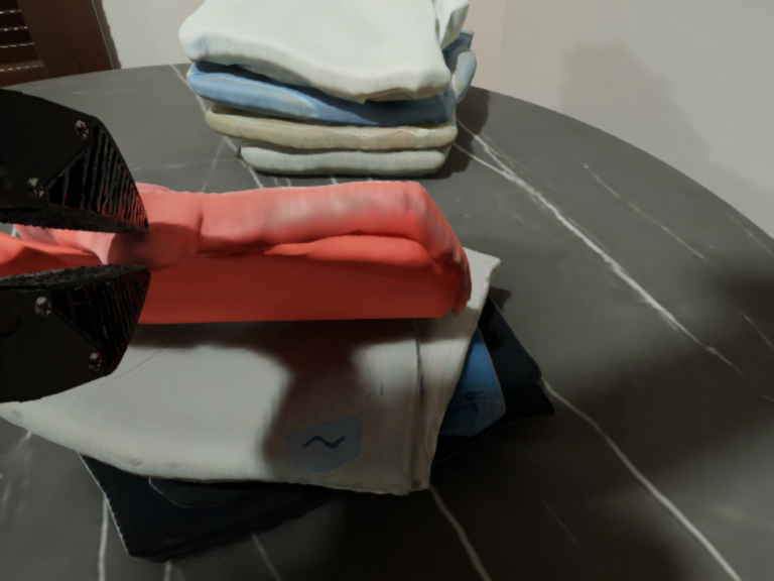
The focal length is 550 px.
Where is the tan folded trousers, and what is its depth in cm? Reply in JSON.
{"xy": [286, 136], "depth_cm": 58.4}
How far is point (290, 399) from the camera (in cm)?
29.6
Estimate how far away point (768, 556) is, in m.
0.31
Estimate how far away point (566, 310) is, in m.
0.47
